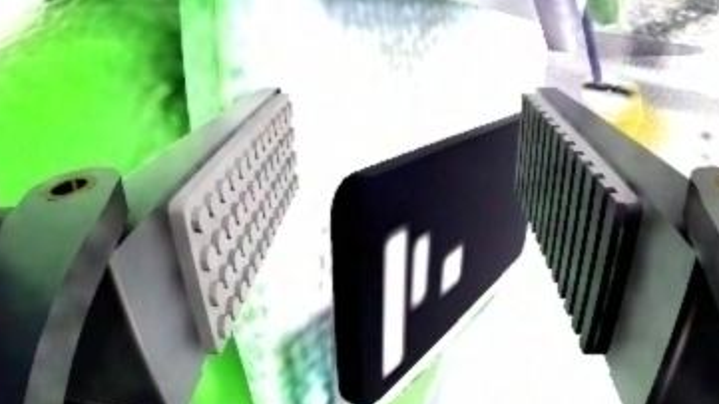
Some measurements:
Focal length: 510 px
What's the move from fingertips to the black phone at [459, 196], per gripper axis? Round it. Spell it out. Right two centimetres; down four centimetres; forward six centimetres.
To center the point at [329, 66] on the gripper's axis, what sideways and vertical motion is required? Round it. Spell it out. Left two centimetres; up one centimetre.
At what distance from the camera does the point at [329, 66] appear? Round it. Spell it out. Twelve centimetres.
